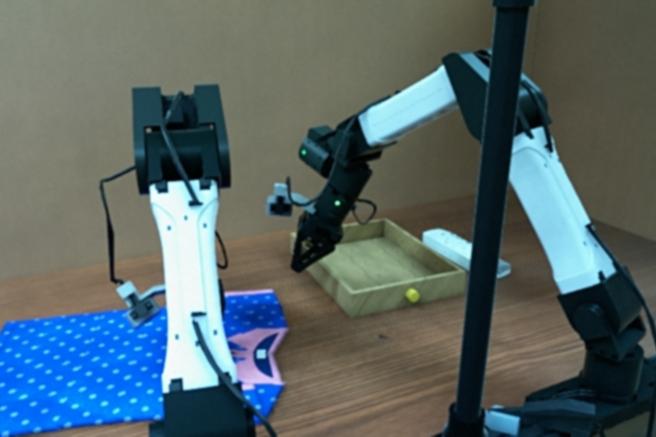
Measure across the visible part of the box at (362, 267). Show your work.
Actual size ≈ 23.0 cm
Opposite edges: (315, 278), (437, 252)
Size in pixels = √((437 − 315)² + (278 − 252)²) = 125 px
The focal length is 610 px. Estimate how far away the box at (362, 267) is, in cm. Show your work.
Depth = focal length × actual size / size in pixels = 610 × 23.0 / 125 = 112.2 cm
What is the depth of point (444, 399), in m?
0.785
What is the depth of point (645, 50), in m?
1.228
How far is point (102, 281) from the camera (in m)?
1.125
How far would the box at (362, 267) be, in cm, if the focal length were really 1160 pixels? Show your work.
Depth = focal length × actual size / size in pixels = 1160 × 23.0 / 125 = 213.4 cm
